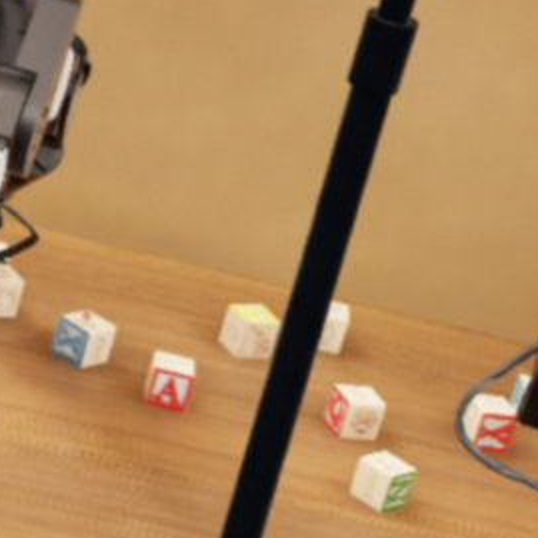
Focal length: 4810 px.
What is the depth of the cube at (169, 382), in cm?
344.9
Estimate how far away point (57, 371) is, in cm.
341.7
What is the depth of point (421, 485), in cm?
340.0
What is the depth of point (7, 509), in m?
3.196
